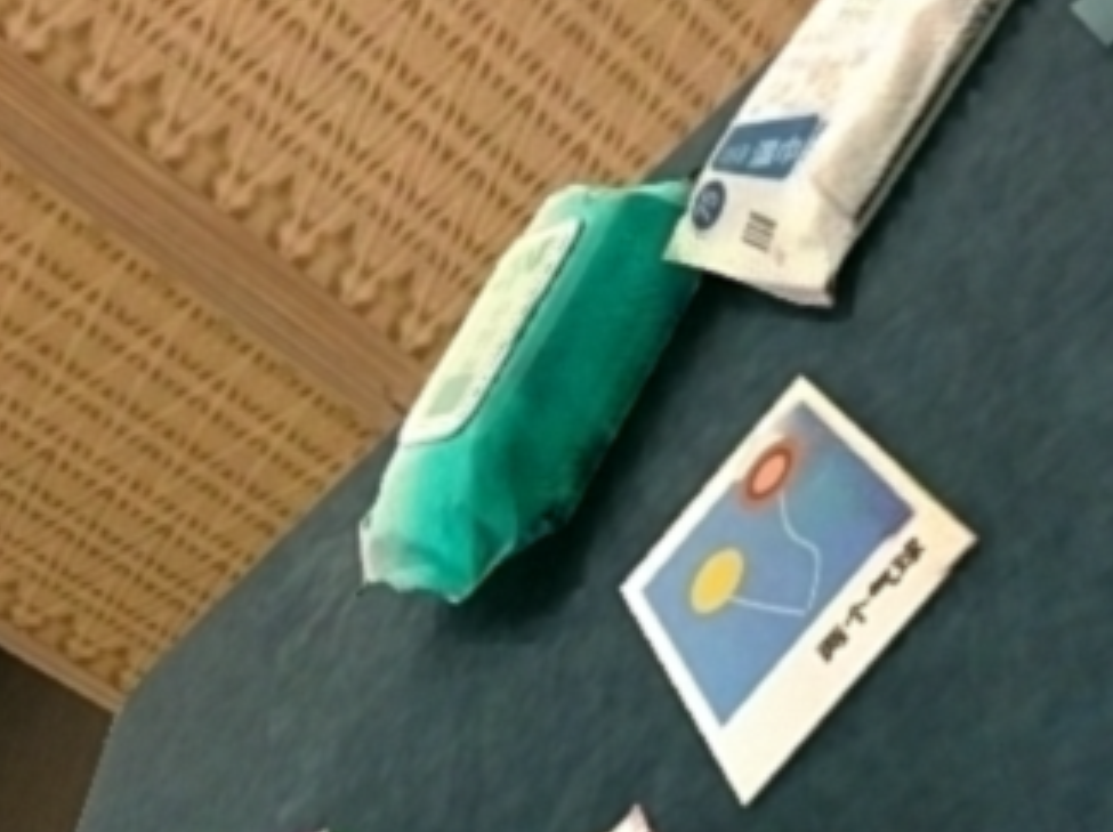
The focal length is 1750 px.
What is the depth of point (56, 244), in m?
1.217
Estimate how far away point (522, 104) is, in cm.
129.2
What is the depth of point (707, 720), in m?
0.508
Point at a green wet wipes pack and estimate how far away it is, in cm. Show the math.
Position in the image: (597, 320)
Endpoints: (421, 588), (645, 185)
Apparent span = sqrt((645 - 421)^2 + (588 - 185)^2) = 461 px
Real span: about 17.5 cm
Distance = focal length * real span / apparent span = 1750 * 17.5 / 461 = 66.4 cm
